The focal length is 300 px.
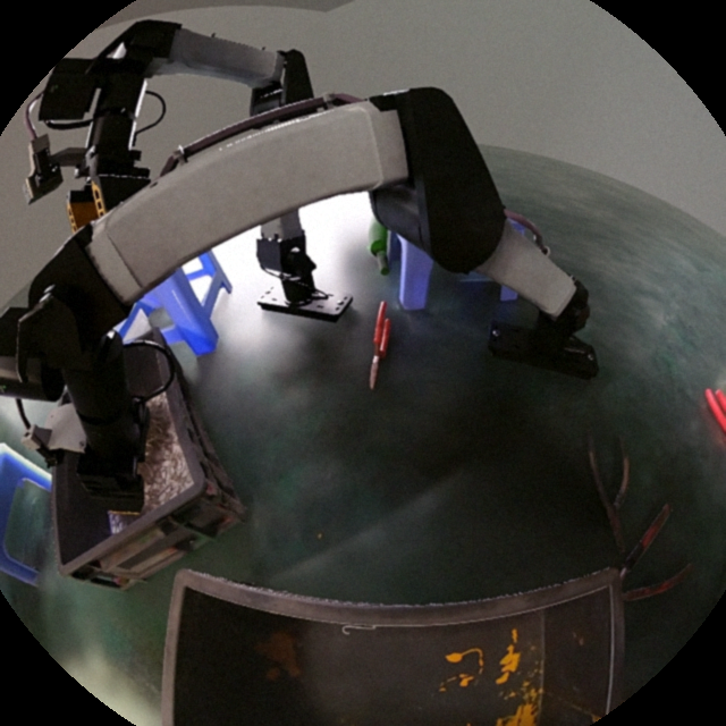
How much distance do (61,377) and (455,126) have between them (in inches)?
12.75

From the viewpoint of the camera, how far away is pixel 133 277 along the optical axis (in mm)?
119

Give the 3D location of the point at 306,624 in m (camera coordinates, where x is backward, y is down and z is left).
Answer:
(-0.209, 0.260, 0.056)

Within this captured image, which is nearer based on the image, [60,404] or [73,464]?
[73,464]

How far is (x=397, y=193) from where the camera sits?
0.599ft

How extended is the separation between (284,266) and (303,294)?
0.083 meters

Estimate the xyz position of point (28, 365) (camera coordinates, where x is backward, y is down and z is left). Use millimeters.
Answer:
(-113, 2, 240)

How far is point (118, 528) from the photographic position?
0.269 m

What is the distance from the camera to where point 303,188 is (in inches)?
5.36

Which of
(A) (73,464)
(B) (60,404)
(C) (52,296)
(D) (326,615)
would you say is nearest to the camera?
(C) (52,296)

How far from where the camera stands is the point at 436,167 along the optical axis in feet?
0.427

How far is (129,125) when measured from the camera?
171 mm

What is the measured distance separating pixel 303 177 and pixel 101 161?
224 mm

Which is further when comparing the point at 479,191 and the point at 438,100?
the point at 479,191

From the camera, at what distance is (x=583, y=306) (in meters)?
0.299

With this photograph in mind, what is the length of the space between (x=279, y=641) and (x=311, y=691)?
0.214 ft

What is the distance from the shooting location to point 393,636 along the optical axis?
0.196 m
